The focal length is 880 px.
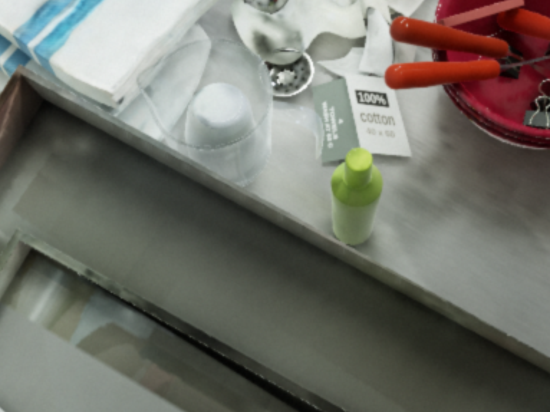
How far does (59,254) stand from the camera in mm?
545

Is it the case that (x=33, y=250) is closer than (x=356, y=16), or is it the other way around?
(x=33, y=250)

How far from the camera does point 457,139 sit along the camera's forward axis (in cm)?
67.4

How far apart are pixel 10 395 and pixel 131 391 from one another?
0.079 metres

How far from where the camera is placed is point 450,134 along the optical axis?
0.676 metres

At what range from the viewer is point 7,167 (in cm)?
60.5

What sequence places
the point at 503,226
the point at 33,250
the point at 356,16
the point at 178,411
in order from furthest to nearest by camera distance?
1. the point at 356,16
2. the point at 503,226
3. the point at 33,250
4. the point at 178,411

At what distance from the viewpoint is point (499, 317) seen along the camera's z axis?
62.1 cm

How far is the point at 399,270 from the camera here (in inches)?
25.11

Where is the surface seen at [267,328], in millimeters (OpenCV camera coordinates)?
(-5, 77, 552)

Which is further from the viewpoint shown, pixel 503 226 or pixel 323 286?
pixel 503 226

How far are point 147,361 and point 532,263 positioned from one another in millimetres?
285

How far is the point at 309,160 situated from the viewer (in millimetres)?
674

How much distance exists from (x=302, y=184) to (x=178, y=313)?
159 mm

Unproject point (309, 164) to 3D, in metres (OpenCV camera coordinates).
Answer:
(0.026, -0.031, 0.673)

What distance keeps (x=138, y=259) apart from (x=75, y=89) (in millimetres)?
161

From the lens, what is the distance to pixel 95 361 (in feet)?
1.781
